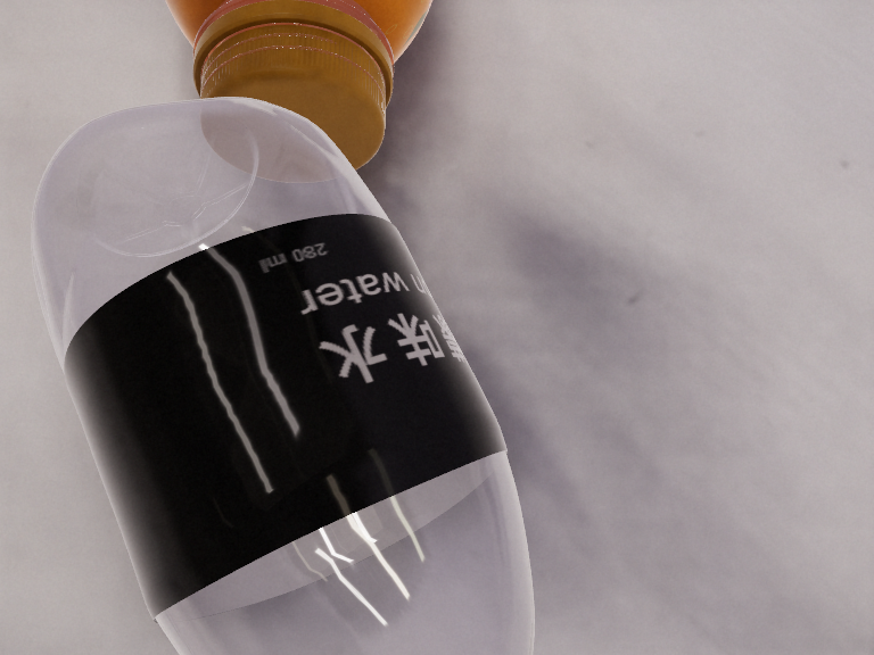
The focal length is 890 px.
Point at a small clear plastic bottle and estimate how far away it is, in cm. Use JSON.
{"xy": [293, 447], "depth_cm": 11.6}
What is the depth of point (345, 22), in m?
0.172
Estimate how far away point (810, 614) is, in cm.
17.3
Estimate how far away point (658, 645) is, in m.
0.169
